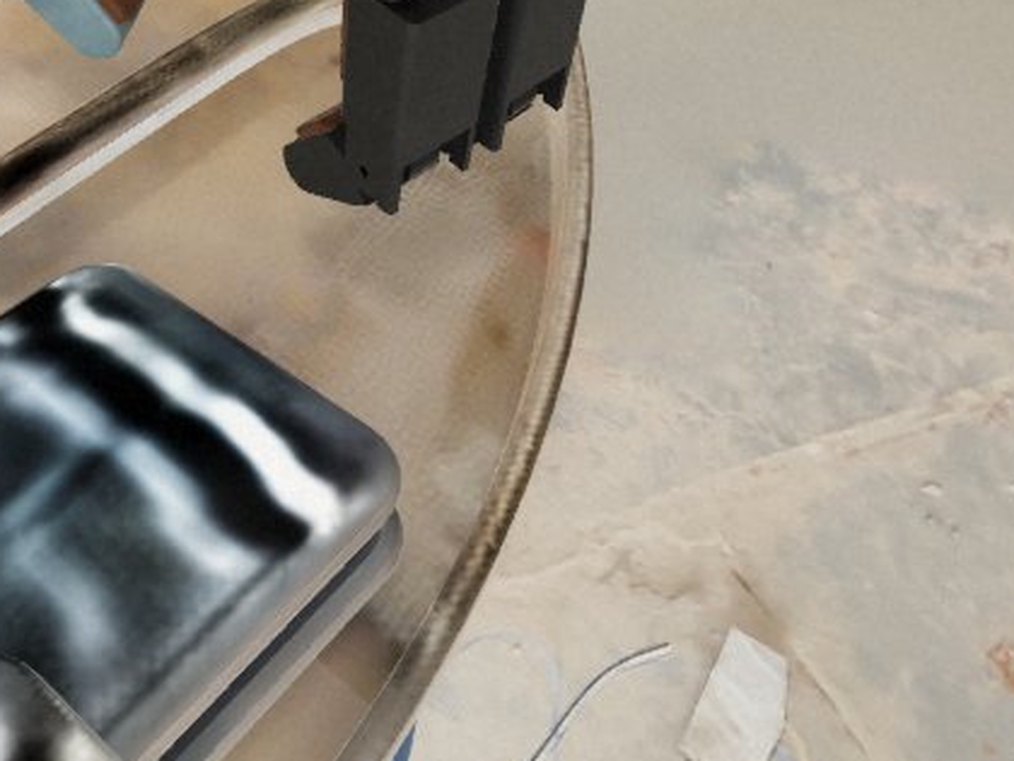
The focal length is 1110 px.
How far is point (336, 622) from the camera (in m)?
0.18
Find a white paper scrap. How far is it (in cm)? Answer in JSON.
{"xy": [752, 672], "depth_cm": 110.6}
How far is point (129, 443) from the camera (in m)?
0.19
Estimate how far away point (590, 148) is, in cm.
27.1
